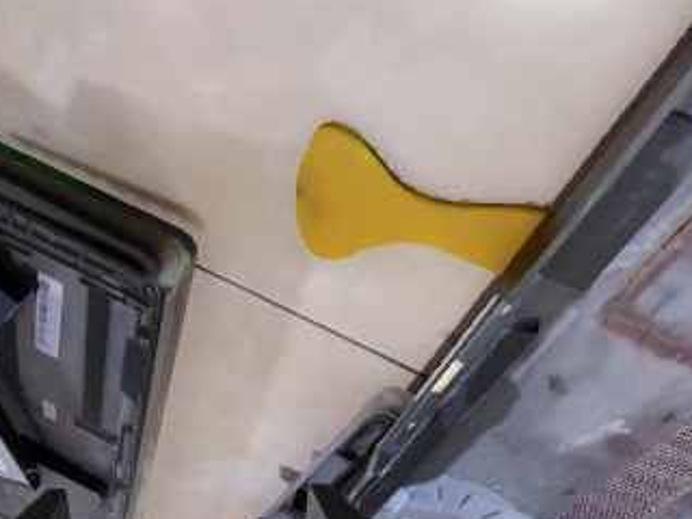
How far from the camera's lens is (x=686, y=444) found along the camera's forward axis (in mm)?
259

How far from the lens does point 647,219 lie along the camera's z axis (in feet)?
0.690

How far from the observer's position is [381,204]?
9.58 inches

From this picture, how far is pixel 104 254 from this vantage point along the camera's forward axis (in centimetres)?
24.6

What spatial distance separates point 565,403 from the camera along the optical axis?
261 mm

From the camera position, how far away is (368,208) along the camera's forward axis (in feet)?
0.806

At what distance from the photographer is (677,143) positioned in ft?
0.649

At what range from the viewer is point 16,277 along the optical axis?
11.08 inches
